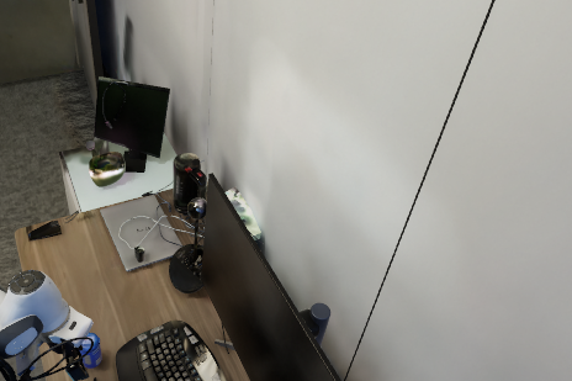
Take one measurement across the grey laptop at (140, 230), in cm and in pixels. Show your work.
True size ≈ 20.3 cm
Edges: (114, 242), (167, 219)
Size in the image = sqrt((167 - 114)^2 + (242 - 219)^2) = 58 px
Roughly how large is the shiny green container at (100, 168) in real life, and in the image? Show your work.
True size ≈ 15.8 cm
Edges: (90, 173), (125, 164)
Size in the image = sqrt((125 - 90)^2 + (173 - 164)^2) = 36 px
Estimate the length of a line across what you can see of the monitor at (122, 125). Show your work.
True size ≈ 30.2 cm
Edges: (94, 121), (163, 132)
Size in the image = sqrt((163 - 94)^2 + (132 - 121)^2) = 70 px
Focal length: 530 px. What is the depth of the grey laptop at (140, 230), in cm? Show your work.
Distance from the camera = focal length * true size / size in the image = 530 * 20.3 / 58 = 185.5 cm
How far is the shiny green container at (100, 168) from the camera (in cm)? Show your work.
Distance from the camera = focal length * true size / size in the image = 530 * 15.8 / 36 = 232.6 cm
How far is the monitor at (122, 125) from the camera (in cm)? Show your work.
Distance from the camera = focal length * true size / size in the image = 530 * 30.2 / 70 = 228.7 cm
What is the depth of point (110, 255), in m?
1.770
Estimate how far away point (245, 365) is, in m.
1.367
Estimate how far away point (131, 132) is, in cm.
234.2
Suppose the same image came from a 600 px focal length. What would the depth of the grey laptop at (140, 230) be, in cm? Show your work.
Distance from the camera = focal length * true size / size in the image = 600 * 20.3 / 58 = 210.0 cm
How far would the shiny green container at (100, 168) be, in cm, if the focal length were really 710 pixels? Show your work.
Distance from the camera = focal length * true size / size in the image = 710 * 15.8 / 36 = 311.6 cm
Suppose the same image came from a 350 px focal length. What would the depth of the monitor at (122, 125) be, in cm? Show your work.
Distance from the camera = focal length * true size / size in the image = 350 * 30.2 / 70 = 151.0 cm
